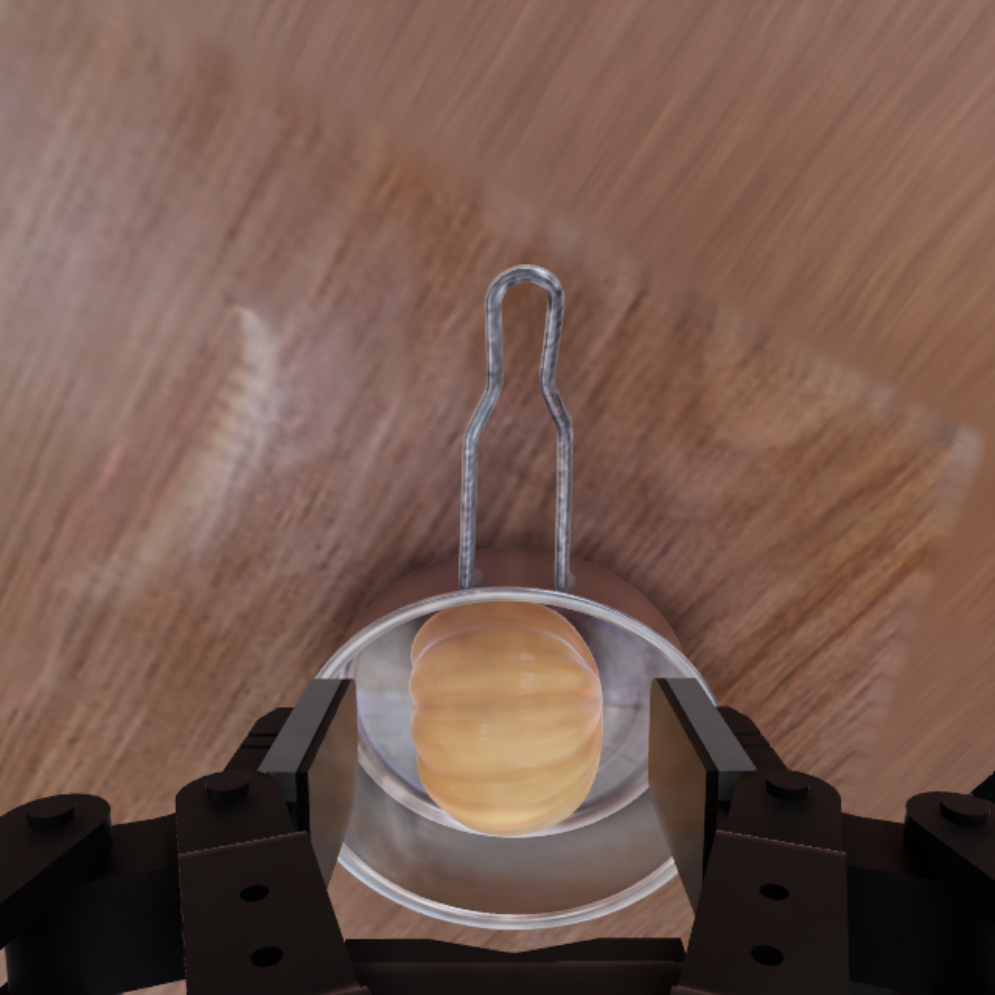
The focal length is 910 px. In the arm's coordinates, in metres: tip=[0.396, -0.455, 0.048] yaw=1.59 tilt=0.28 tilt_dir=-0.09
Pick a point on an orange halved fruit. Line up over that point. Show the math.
Orange halved fruit: pixel (499, 722)
Where the gripper would land: (508, 578)
Offset right in the image ≈ -0.002 m
Offset up in the image ≈ -0.029 m
Image right, in the arm's axes = (cos(yaw), sin(yaw)) = (cos(1.59), sin(1.59)) = (-0.019, 1.000)
Image up, in the arm's axes = (-sin(yaw), cos(yaw)) = (-1.000, -0.019)
Move = offset right × image right + offset up × image up = -0.002 × (-0.019, 1.000) + (-0.029) × (-1.000, -0.019) = (0.029, -0.001) m
Goal = tip + move = (0.396, -0.455) + (0.029, -0.001) = (0.425, -0.456) m
Distance to move = √(0.029² + (-0.001)²) = 0.029 m
Already lined up (within 0.02 m)? 0.029 ≥ 0.02, so no
